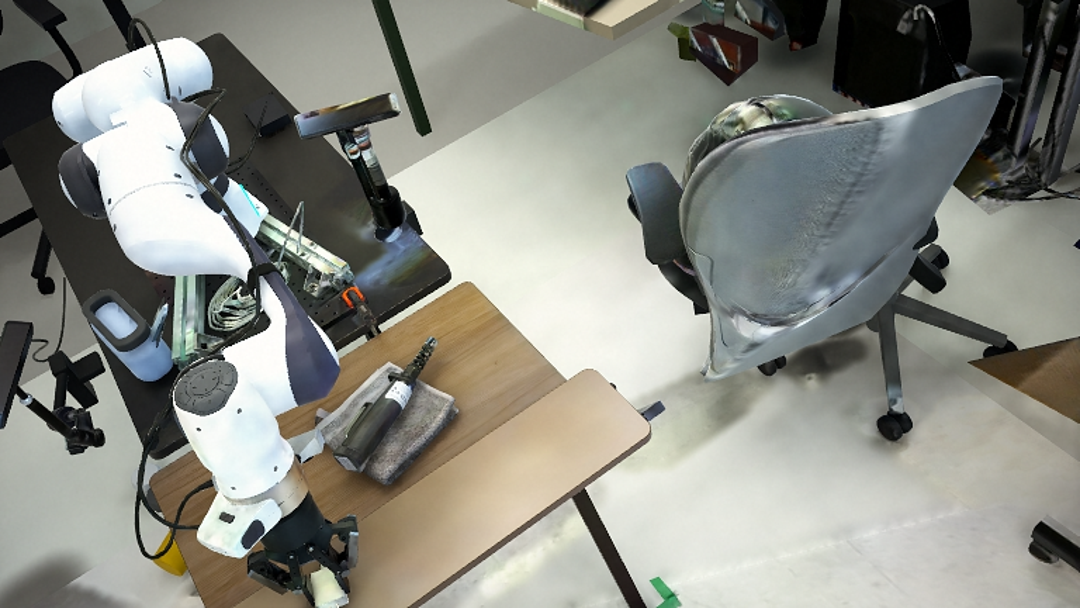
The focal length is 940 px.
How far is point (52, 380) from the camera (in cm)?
272.4
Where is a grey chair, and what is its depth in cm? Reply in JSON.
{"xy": [809, 235], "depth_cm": 161.8}
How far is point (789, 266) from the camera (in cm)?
168.3
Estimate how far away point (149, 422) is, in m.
1.589
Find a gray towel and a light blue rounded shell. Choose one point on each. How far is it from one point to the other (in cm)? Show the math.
Gray towel: at (425, 400), depth ~ 149.4 cm
Light blue rounded shell: at (123, 339), depth ~ 157.1 cm
Difference in the image plane ~ 52.6 cm
Depth difference = 157.1 - 149.4 = 7.7 cm
Straight-line distance = sqrt(difference in the image plane**2 + depth difference**2) = sqrt(52.6**2 + 7.7**2) = 53.2 cm
